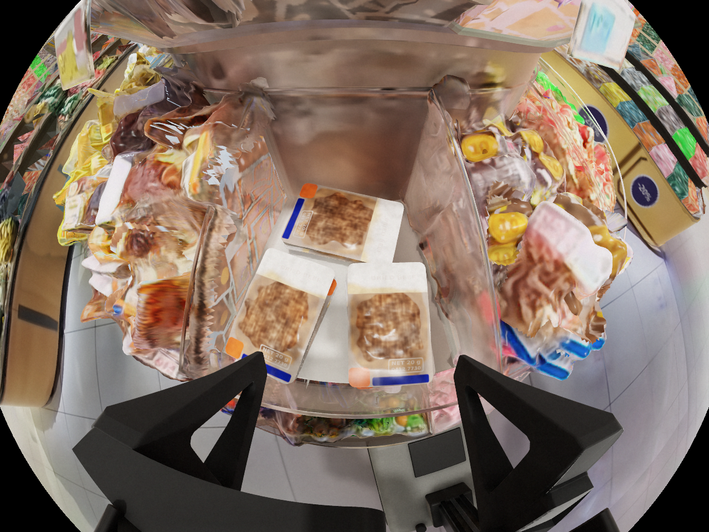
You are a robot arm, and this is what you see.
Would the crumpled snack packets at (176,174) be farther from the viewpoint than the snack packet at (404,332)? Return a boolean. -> false
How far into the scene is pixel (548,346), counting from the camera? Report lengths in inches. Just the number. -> 5.9
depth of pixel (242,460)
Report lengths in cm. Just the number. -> 7.8
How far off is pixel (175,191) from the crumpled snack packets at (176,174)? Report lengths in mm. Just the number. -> 13
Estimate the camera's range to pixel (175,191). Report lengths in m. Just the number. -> 0.160
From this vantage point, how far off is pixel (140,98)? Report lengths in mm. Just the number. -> 188
